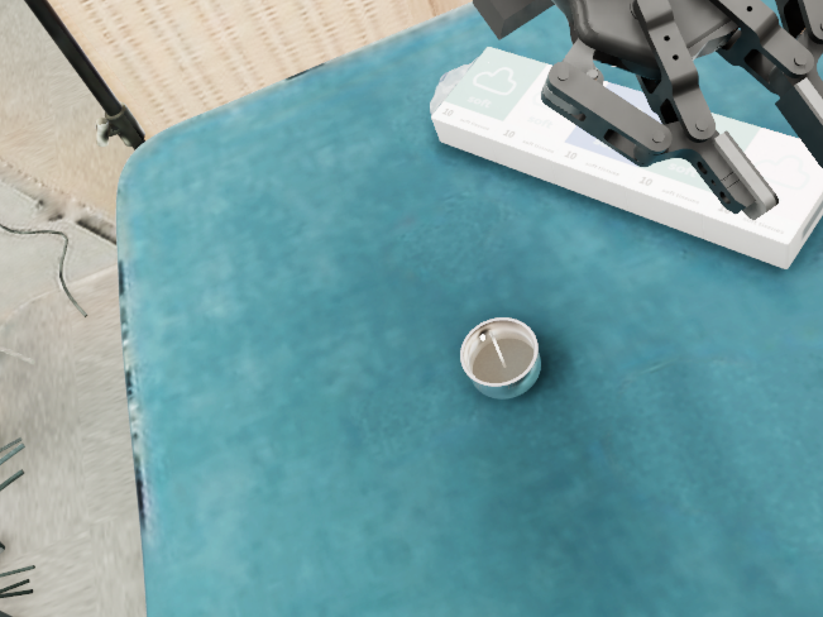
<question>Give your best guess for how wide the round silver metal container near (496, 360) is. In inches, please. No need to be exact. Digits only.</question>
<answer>2</answer>
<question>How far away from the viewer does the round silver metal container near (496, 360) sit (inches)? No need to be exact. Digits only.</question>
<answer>26</answer>
